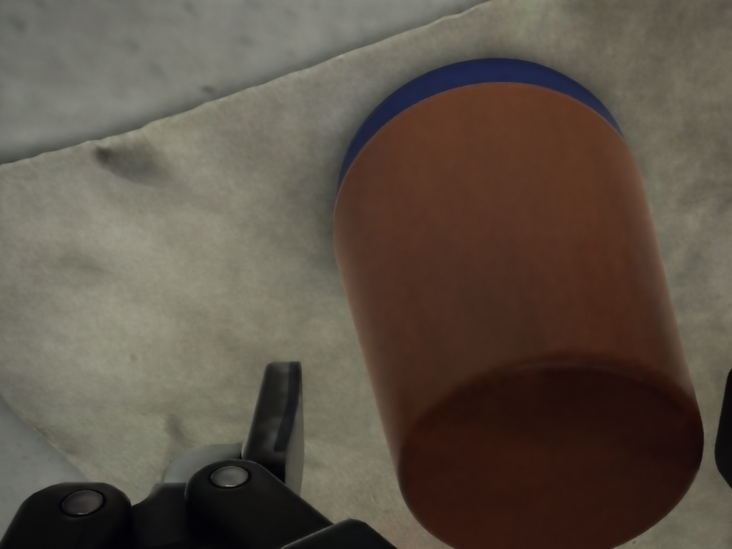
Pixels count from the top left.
> Is the surface at (387, 245) nearer to the point the photo was taken from than the orange cup near (601, 441)?
[A] No [B] Yes
[A] No
> From the camera, how far is the surface at (32, 348)?
[A] 0.247 m [B] 0.144 m
[A] 0.247 m
> The surface at (721, 372) and the surface at (552, 28): which of them is farther from the lens?
[A] the surface at (721, 372) [B] the surface at (552, 28)
[A] the surface at (721, 372)
